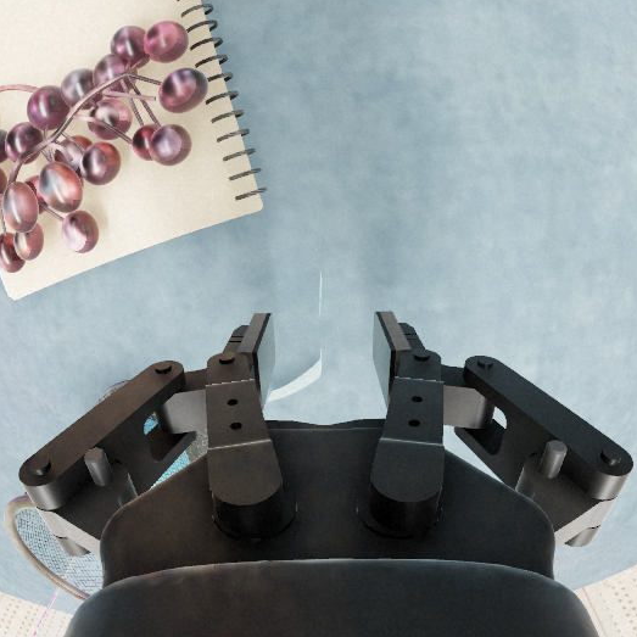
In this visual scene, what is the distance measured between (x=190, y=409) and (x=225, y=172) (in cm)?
9.5

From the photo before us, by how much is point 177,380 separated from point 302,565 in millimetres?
87

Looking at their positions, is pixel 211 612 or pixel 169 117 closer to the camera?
pixel 211 612

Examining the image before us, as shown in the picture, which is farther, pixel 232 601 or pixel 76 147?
pixel 76 147

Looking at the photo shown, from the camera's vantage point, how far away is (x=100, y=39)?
0.127m

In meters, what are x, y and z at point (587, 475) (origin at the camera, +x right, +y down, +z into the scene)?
(0.056, 0.034, 0.067)

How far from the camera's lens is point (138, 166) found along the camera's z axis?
0.492 feet

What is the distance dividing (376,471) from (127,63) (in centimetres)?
15.7

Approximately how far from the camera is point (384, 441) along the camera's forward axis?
2.74 inches

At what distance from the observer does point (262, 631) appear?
2.3 cm

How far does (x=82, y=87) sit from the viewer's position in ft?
0.387

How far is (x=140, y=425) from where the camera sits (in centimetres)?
9.2

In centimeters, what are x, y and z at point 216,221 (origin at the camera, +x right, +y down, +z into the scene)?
(-4.3, -4.0, 15.9)

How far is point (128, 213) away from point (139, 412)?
0.103 meters

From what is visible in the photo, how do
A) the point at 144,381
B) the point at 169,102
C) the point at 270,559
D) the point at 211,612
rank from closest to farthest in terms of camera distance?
the point at 211,612
the point at 270,559
the point at 144,381
the point at 169,102

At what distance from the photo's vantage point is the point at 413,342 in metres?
0.135

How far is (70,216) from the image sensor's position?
0.460 ft
